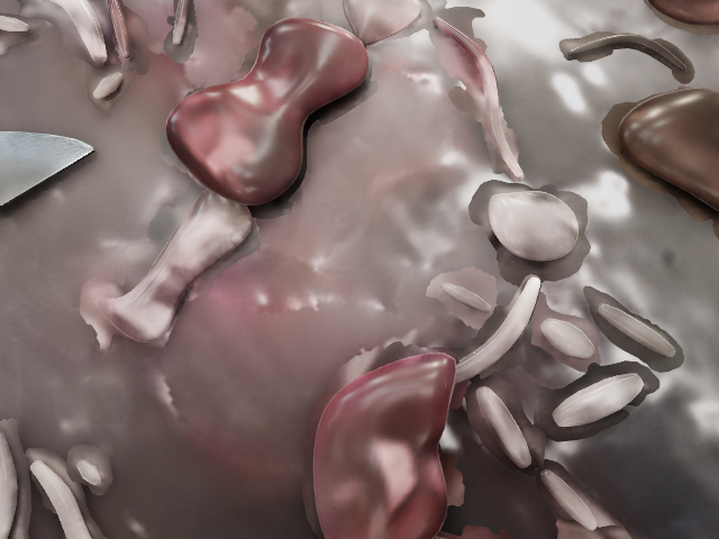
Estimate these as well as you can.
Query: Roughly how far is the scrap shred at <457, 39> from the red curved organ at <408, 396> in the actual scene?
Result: approx. 13.8 centimetres
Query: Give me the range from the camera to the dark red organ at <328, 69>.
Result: approx. 16.8 centimetres
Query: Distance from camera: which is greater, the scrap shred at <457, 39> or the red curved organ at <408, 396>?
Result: the scrap shred
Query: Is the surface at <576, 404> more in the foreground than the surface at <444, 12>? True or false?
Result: true
